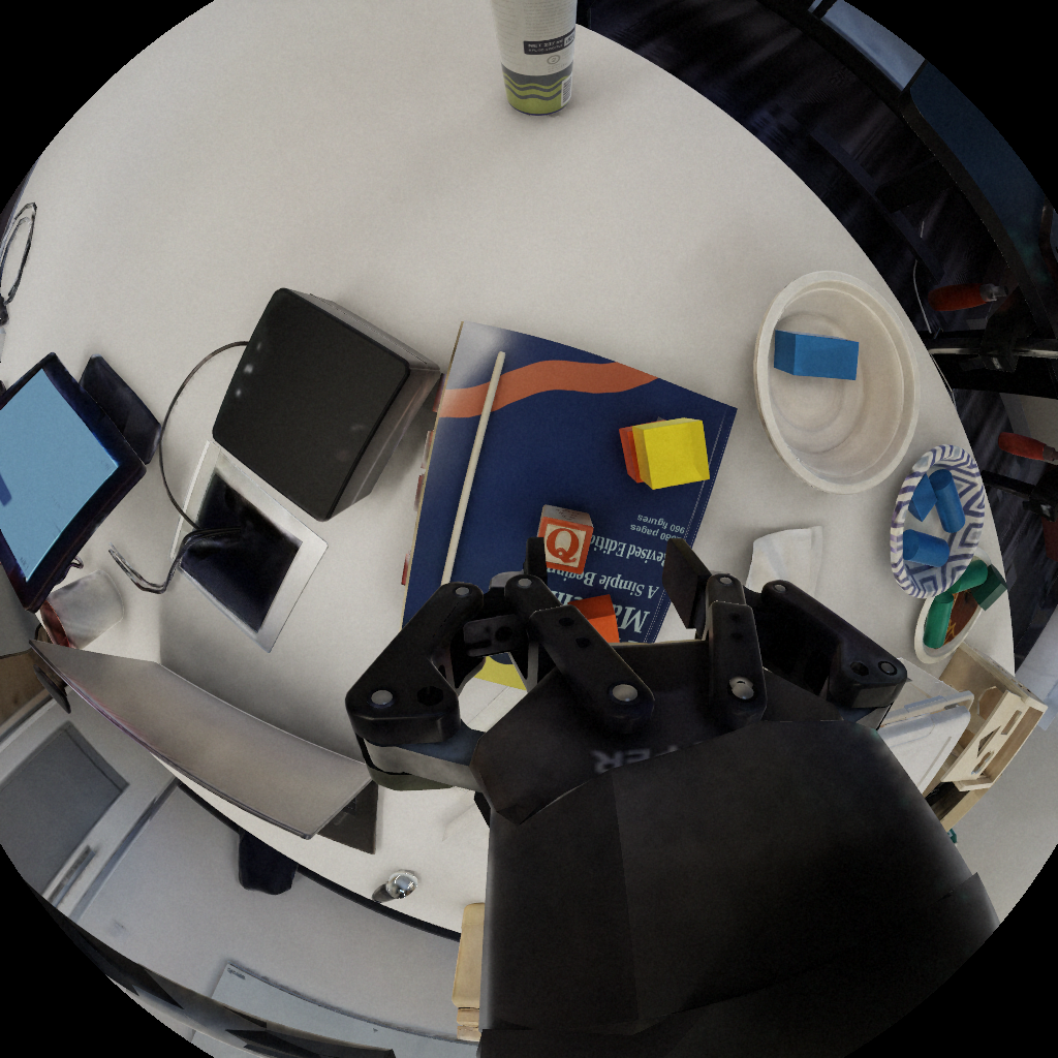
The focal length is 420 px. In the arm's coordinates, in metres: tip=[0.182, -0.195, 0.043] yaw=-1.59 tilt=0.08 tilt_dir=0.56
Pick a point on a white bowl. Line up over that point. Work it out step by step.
White bowl: pixel (798, 411)
Where the gripper would land: (586, 503)
Offset right in the image ≈ 0.169 m
Offset up in the image ≈ 0.070 m
Image right, in the arm's axes = (cos(yaw), sin(yaw)) = (cos(-1.59), sin(-1.59)) = (-0.019, -1.000)
Image up, in the arm's axes = (-sin(yaw), cos(yaw)) = (1.000, -0.019)
Move = offset right × image right + offset up × image up = 0.169 × (-0.019, -1.000) + 0.070 × (1.000, -0.019) = (0.067, -0.170) m
New position = tip + move = (0.182, -0.195) + (0.067, -0.170) = (0.249, -0.365) m
Distance to move = √(0.067² + (-0.170)²) = 0.183 m
Lined up before moving (within 0.02 m)? 0.183 ≥ 0.02, so no
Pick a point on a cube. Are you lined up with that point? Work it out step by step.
Cube: pixel (560, 551)
Where the gripper would land: (586, 503)
Offset right in the image ≈ -0.017 m
Offset up in the image ≈ -0.020 m
Image right, in the arm's axes = (cos(yaw), sin(yaw)) = (cos(-1.59), sin(-1.59)) = (-0.019, -1.000)
Image up, in the arm's axes = (-sin(yaw), cos(yaw)) = (1.000, -0.019)
Move = offset right × image right + offset up × image up = -0.017 × (-0.019, -1.000) + (-0.020) × (1.000, -0.019) = (-0.020, 0.017) m
New position = tip + move = (0.182, -0.195) + (-0.020, 0.017) = (0.162, -0.178) m
Distance to move = √((-0.020)² + 0.017²) = 0.026 m
Lined up (within 0.02 m)? 0.026 ≥ 0.02, so no
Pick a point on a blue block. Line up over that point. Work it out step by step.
Blue block: pixel (800, 345)
Where the gripper would land: (586, 503)
Offset right in the image ≈ 0.147 m
Offset up in the image ≈ 0.115 m
Image right, in the arm's axes = (cos(yaw), sin(yaw)) = (cos(-1.59), sin(-1.59)) = (-0.019, -1.000)
Image up, in the arm's axes = (-sin(yaw), cos(yaw)) = (1.000, -0.019)
Move = offset right × image right + offset up × image up = 0.147 × (-0.019, -1.000) + 0.115 × (1.000, -0.019) = (0.112, -0.149) m
New position = tip + move = (0.182, -0.195) + (0.112, -0.149) = (0.294, -0.344) m
Distance to move = √(0.112² + (-0.149)²) = 0.186 m
Lined up before moving (within 0.02 m)? 0.186 ≥ 0.02, so no
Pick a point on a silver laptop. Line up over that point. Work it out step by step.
Silver laptop: pixel (141, 705)
Where the gripper would land: (586, 503)
Offset right in the image ≈ -0.378 m
Offset up in the image ≈ -0.163 m
Image right, in the arm's axes = (cos(yaw), sin(yaw)) = (cos(-1.59), sin(-1.59)) = (-0.019, -1.000)
Image up, in the arm's axes = (-sin(yaw), cos(yaw)) = (1.000, -0.019)
Move = offset right × image right + offset up × image up = -0.378 × (-0.019, -1.000) + (-0.163) × (1.000, -0.019) = (-0.156, 0.381) m
New position = tip + move = (0.182, -0.195) + (-0.156, 0.381) = (0.026, 0.186) m
Distance to move = √((-0.156)² + 0.381²) = 0.412 m
Lined up before moving (within 0.02 m)? 0.412 ≥ 0.02, so no
